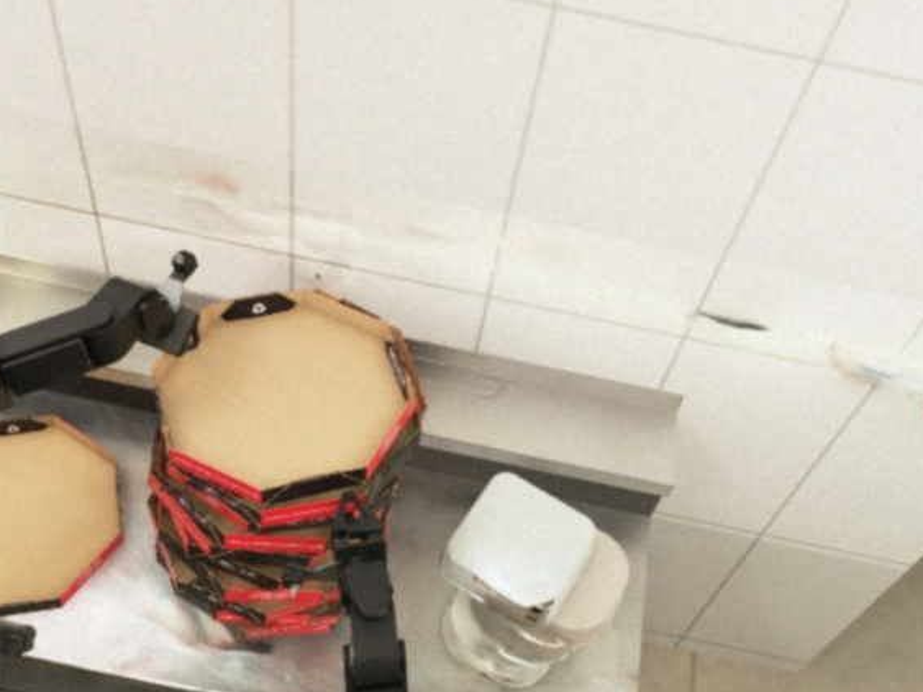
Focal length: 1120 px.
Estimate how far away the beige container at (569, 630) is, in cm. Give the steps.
Physical span ≈ 18.9 cm
Opposite edges: (557, 647), (620, 547)
Span in the image = √((620 - 557)² + (647 - 547)²) = 118 px
Distance from the camera = focal length · physical span / span in the image = 1120 · 18.9 / 118 = 179.4 cm
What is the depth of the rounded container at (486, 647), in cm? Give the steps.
Physical span ≈ 18.9 cm
Opposite edges: (444, 611), (530, 685)
Span in the image = √((530 - 444)² + (685 - 611)²) = 113 px
Distance from the camera = focal length · physical span / span in the image = 1120 · 18.9 / 113 = 187.3 cm
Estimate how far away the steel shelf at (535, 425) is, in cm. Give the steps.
Physical span ≈ 18.7 cm
Opposite edges: (527, 467), (548, 367)
Span in the image = √((548 - 527)² + (467 - 367)²) = 102 px
Distance from the camera = focal length · physical span / span in the image = 1120 · 18.7 / 102 = 205.3 cm
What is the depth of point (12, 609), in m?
1.808
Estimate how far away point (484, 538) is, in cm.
172.4
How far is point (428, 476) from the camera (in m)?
2.073
